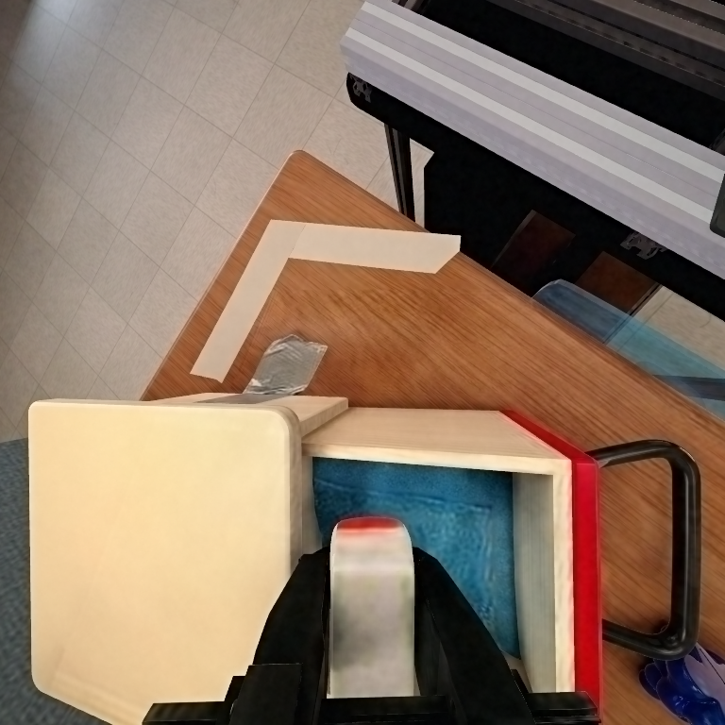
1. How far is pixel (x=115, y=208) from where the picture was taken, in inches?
45.3 inches.
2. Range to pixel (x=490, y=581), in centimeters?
12.4 centimeters.
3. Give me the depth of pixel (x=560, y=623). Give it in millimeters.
85 millimeters.
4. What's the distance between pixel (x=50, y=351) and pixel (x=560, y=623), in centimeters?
203.1 centimeters.
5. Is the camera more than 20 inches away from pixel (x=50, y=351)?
Yes.
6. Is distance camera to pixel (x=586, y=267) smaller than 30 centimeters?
No.
